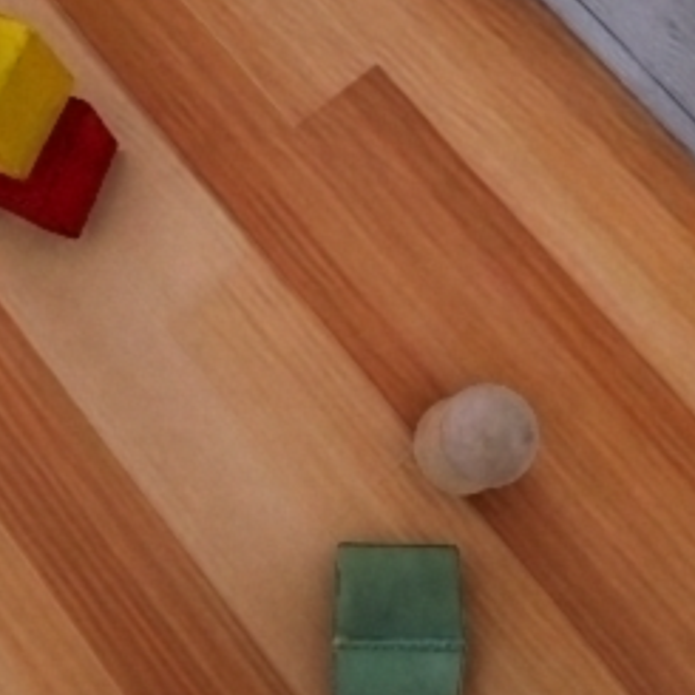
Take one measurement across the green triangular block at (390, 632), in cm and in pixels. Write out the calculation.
Actual size: about 3.0 cm
Opposite edges: (331, 630), (464, 635)
Size in pixels = sqrt((464 - 331)^2 + (635 - 630)^2) = 133 px
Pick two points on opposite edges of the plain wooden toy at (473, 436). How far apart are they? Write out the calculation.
Actual size: about 1.9 cm
Opposite edges: (453, 395), (499, 486)
Size in pixels = sqrt((499 - 453)^2 + (486 - 395)^2) = 102 px
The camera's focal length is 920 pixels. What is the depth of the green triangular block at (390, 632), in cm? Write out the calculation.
Depth = focal length * actual size / size in pixels = 920 * 3.0 / 133 = 20.8 cm
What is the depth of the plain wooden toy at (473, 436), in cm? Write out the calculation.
Depth = focal length * actual size / size in pixels = 920 * 1.9 / 102 = 17.1 cm
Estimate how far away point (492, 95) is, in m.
0.260
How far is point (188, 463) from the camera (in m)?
0.233
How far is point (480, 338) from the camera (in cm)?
24.3
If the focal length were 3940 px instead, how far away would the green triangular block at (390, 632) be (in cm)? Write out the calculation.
Depth = focal length * actual size / size in pixels = 3940 * 3.0 / 133 = 88.9 cm
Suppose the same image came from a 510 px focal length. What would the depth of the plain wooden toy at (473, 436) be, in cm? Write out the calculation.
Depth = focal length * actual size / size in pixels = 510 * 1.9 / 102 = 9.5 cm
